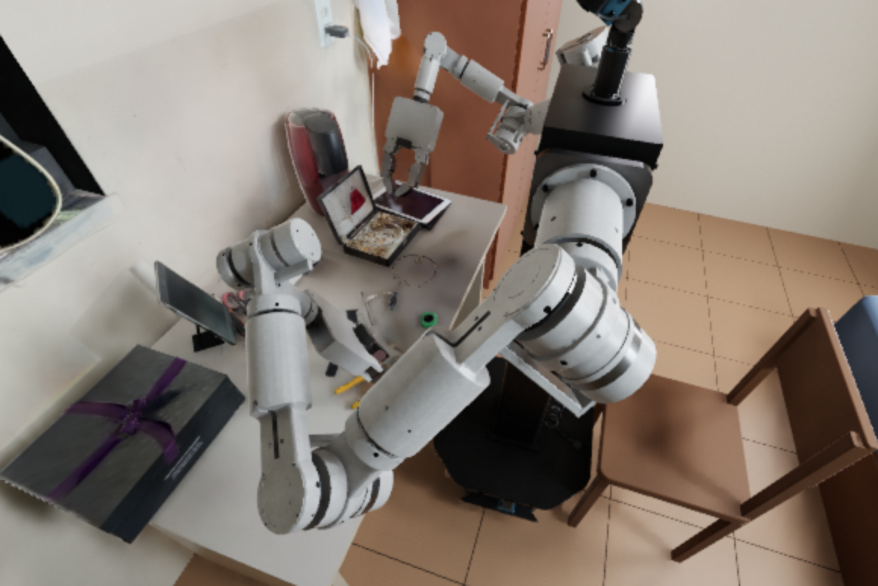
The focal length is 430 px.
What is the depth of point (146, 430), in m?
0.78
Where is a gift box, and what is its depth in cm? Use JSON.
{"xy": [118, 430], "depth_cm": 78.3}
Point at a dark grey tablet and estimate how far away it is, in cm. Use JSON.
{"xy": [212, 311], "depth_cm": 99.9}
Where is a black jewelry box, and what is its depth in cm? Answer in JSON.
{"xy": [333, 191], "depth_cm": 121.9}
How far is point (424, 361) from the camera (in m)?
0.45
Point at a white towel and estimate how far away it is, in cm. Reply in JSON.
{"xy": [379, 34], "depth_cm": 147.7}
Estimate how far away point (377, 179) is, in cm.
155.3
